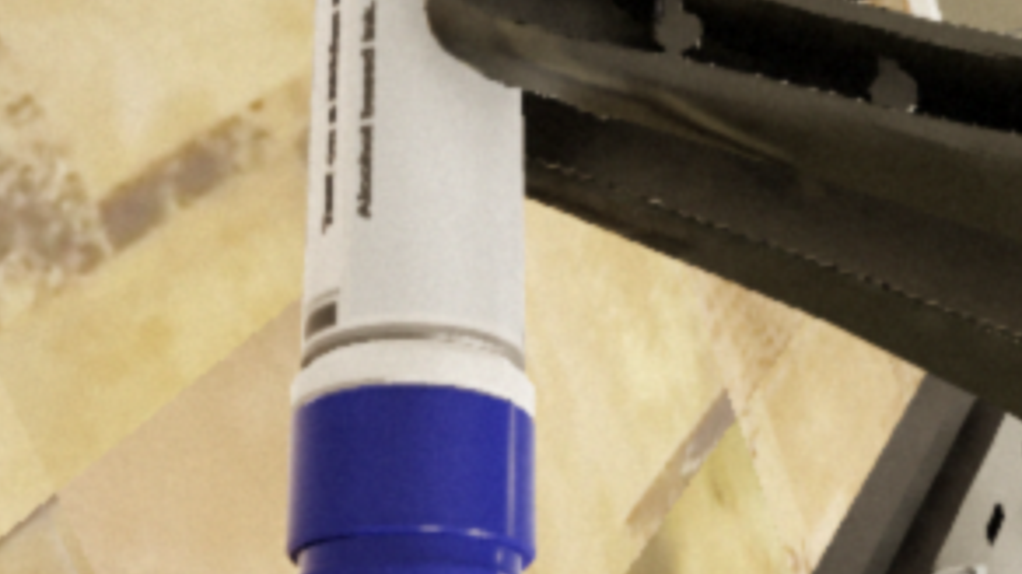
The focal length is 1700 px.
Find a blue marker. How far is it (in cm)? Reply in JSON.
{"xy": [439, 288], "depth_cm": 10.5}
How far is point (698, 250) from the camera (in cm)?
12.4
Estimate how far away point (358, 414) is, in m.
0.102
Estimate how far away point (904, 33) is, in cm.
10.3
